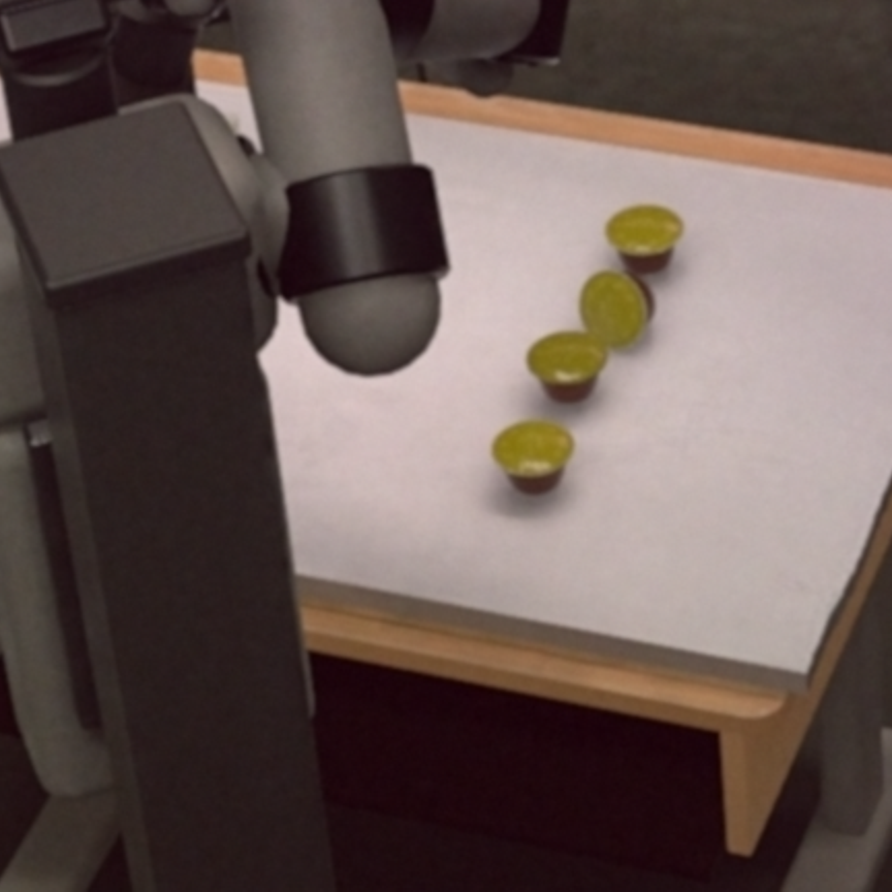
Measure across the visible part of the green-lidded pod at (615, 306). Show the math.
Physical span ≈ 5.6 cm
Edge pixels: (584, 282), (644, 328)
Apparent span = sqrt((644 - 584)^2 + (328 - 282)^2) = 76 px
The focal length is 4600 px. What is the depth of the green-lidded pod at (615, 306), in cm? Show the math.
Depth = focal length * physical span / apparent span = 4600 * 5.6 / 76 = 338.9 cm
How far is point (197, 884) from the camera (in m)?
2.578
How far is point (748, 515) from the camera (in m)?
3.057
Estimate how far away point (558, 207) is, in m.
3.334
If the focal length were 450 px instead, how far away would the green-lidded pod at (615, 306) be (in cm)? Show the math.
Depth = focal length * physical span / apparent span = 450 * 5.6 / 76 = 33.2 cm
